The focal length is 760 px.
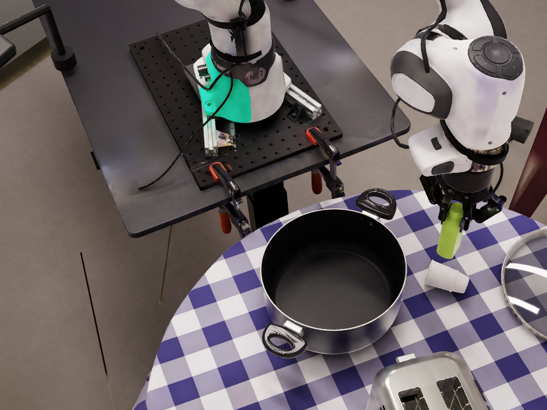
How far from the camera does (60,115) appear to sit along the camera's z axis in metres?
2.782

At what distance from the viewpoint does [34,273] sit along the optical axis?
2.368 m

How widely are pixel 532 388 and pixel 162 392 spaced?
0.602m

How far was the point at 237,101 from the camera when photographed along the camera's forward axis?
1460 mm

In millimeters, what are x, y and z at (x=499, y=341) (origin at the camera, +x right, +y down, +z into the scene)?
(381, 230, 1293)

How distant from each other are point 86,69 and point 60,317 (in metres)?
0.899

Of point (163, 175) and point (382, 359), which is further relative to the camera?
point (163, 175)

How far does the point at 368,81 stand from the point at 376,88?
0.025 m

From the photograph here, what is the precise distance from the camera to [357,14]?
304.5 cm

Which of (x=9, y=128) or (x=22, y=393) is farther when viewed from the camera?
(x=9, y=128)

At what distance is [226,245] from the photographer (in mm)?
2403

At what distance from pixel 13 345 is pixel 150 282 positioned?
437 mm

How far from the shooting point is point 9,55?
126.6 centimetres

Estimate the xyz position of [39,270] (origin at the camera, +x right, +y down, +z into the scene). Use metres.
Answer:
(-0.731, 0.204, 2.376)

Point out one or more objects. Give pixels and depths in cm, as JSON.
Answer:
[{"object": "green bottle", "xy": [449, 235], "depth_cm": 121.4}, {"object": "white container", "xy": [449, 275], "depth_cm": 132.9}, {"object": "black pot", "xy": [343, 296], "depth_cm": 135.3}]

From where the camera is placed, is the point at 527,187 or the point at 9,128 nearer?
the point at 527,187

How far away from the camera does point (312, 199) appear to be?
2497 millimetres

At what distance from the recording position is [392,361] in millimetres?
1278
